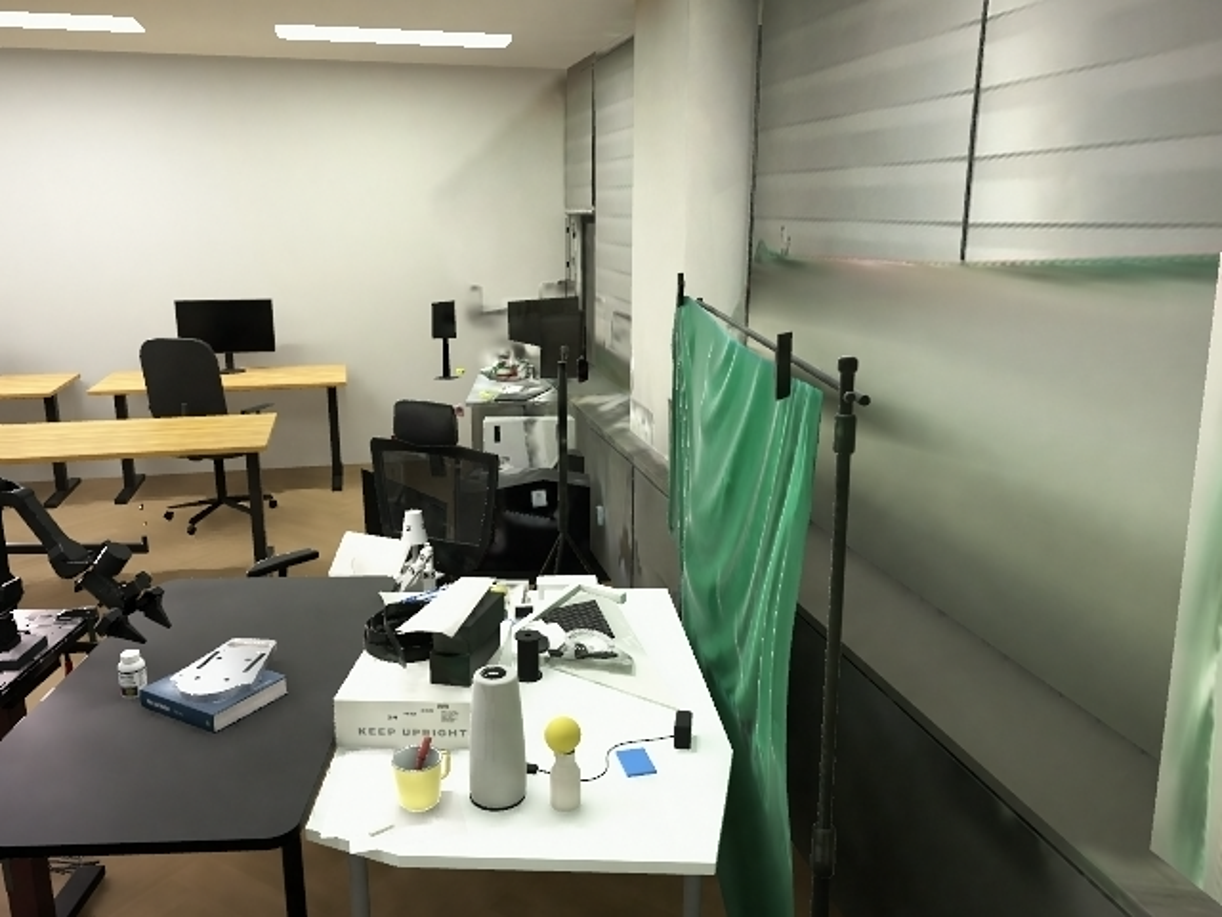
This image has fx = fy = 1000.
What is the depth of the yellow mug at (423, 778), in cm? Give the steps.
Physical span ≈ 9.4 cm
Opposite edges: (395, 778), (444, 778)
Apparent span = 444 − 395 = 49 px
Depth = focal length × physical span / apparent span = 1000 × 9.4 / 49 = 191.8 cm
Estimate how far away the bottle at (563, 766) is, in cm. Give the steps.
Physical span ≈ 18.8 cm
Opposite edges: (563, 716), (563, 811)
Apparent span = 811 − 716 = 95 px
Depth = focal length × physical span / apparent span = 1000 × 18.8 / 95 = 197.9 cm
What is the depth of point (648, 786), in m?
1.991
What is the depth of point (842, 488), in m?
1.580
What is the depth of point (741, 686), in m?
2.216
